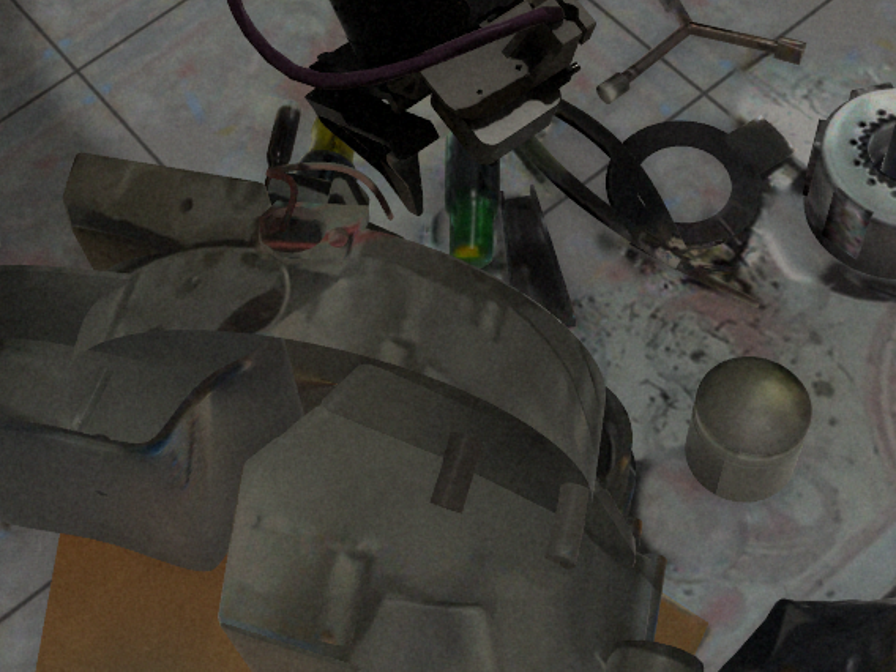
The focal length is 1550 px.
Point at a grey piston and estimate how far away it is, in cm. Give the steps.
Pixel: (731, 442)
Endpoints: (723, 498), (769, 359)
Size in pixels = sqrt((769 - 723)^2 + (498 - 359)^2) = 146 px
Real size: about 8.2 cm
Distance from the camera = focal length * real size / size in pixels = 1550 * 8.2 / 146 = 87.1 cm
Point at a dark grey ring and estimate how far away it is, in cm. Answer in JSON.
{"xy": [674, 131], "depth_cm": 97.0}
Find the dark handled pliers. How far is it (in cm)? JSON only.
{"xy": [563, 112], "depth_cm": 97.7}
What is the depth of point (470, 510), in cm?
68.6
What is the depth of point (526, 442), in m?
0.720
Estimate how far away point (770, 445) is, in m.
0.793
